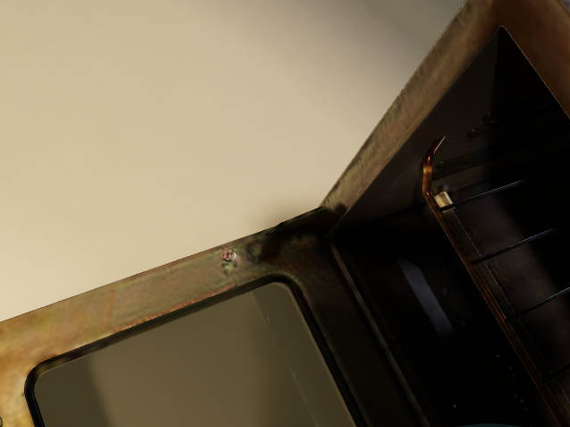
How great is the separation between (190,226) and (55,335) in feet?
0.442

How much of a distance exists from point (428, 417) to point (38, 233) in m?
0.246

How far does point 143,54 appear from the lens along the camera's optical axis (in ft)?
1.441

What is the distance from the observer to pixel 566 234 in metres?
0.381

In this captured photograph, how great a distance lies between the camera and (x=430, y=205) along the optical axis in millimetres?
262

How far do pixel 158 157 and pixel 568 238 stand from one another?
0.899 feet

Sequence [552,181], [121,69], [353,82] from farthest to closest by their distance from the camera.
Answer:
[353,82] > [121,69] > [552,181]

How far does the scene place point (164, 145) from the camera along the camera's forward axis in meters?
0.409

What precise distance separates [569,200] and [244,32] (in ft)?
0.895

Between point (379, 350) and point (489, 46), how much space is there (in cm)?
16.5

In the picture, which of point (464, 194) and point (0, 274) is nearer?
point (0, 274)

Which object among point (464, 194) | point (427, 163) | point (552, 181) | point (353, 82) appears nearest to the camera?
point (427, 163)

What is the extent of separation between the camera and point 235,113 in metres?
0.438

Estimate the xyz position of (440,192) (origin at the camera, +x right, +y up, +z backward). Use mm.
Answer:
(90, 12, -341)

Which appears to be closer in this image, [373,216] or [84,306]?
[84,306]

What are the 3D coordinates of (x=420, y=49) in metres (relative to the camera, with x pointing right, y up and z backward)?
(0.120, 0.145, -0.526)

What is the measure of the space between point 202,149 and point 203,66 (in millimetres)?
75

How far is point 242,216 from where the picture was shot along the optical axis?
1.315ft

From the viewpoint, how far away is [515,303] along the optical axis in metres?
0.346

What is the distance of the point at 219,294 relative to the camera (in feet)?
0.969

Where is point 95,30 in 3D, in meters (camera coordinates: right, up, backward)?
(-0.139, 0.134, -0.437)

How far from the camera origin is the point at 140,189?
1.276 ft

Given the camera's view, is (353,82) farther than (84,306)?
Yes
